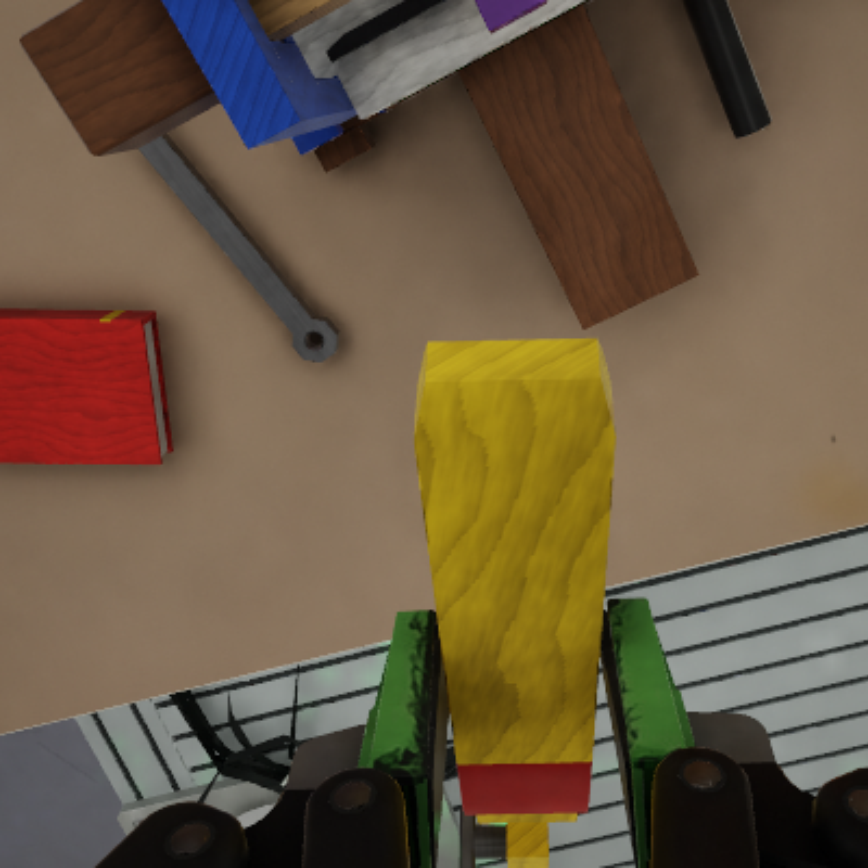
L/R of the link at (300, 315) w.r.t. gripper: left
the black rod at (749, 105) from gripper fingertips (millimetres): 279
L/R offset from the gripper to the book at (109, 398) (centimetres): 18.5 to the left
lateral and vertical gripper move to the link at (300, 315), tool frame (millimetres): 97 to the left, 24 down
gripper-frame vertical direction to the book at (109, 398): down
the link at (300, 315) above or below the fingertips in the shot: above
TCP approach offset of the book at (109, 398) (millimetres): 269
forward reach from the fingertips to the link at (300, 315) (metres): 0.280
